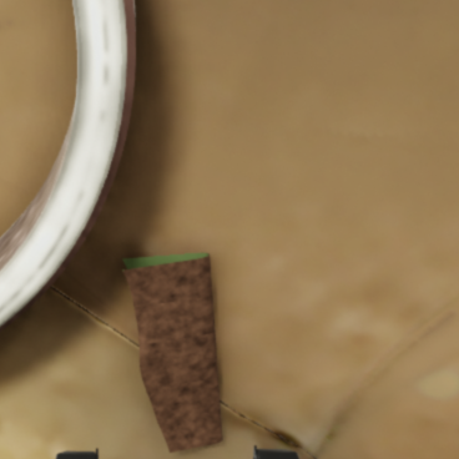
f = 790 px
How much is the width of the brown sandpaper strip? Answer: 1.9 centimeters
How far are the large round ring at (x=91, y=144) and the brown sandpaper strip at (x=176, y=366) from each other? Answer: 7.3 centimeters
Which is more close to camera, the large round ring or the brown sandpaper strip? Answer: the large round ring
